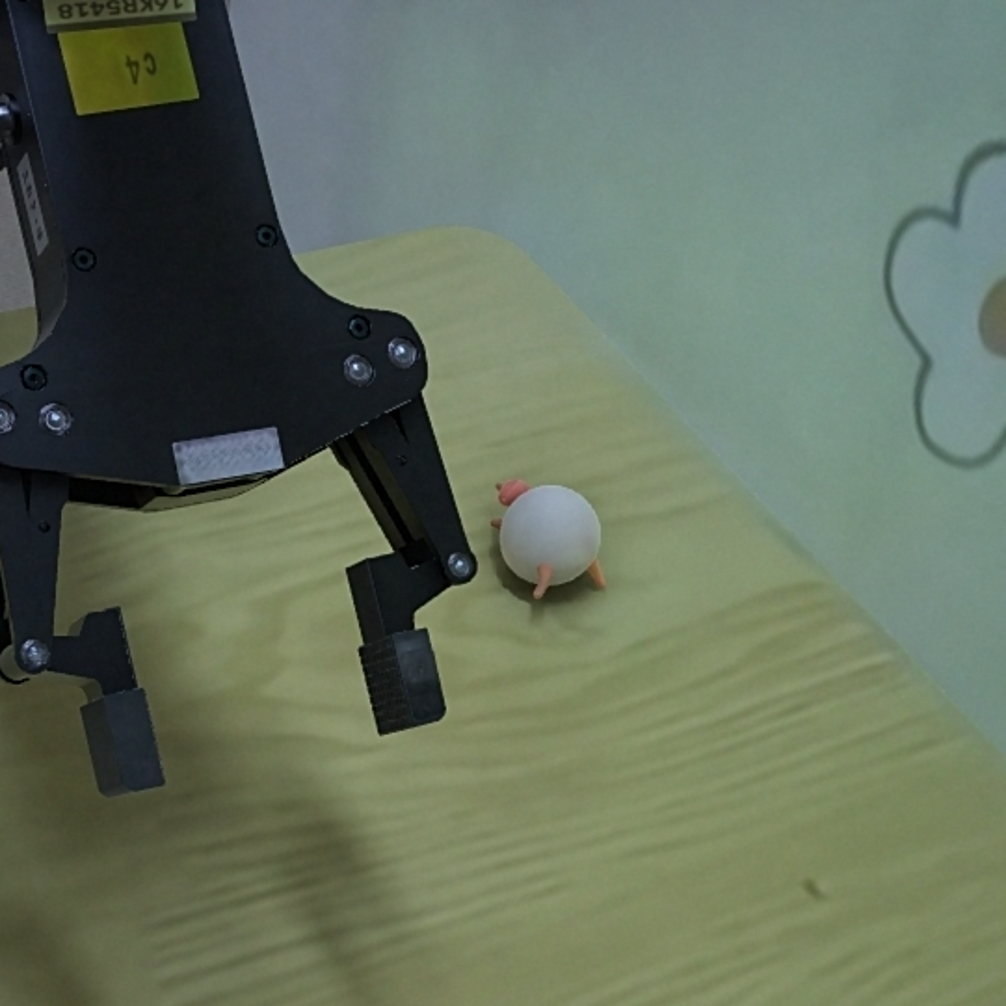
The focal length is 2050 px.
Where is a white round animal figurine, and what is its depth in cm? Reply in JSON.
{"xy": [569, 530], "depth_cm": 54.5}
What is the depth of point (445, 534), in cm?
39.8
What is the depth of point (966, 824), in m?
0.52
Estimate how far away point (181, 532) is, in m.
0.56
